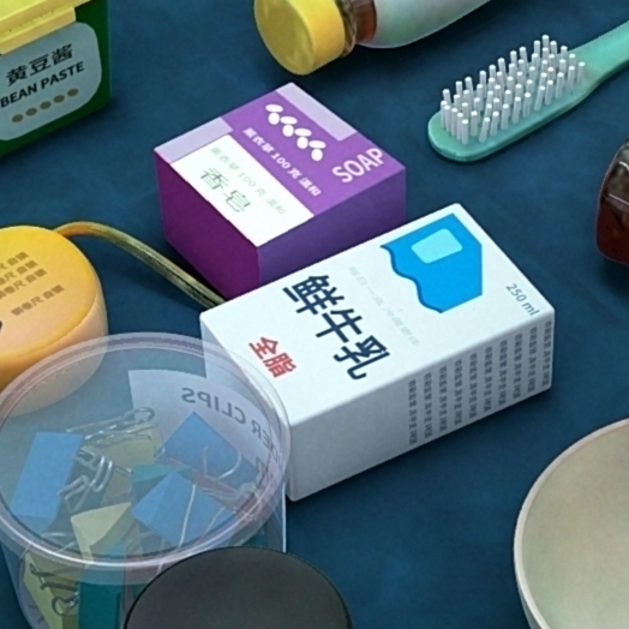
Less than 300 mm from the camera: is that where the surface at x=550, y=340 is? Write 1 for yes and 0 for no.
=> 0
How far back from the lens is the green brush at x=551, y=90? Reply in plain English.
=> Close to 874 mm.
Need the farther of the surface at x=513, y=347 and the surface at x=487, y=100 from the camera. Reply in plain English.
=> The surface at x=487, y=100 is farther.
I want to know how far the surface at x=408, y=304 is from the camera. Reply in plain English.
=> I'd estimate 753 mm.
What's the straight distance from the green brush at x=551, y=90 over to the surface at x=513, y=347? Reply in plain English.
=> About 163 mm apart.
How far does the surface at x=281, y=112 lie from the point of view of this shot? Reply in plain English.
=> About 820 mm from the camera.
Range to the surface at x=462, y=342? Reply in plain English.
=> It's about 739 mm away.
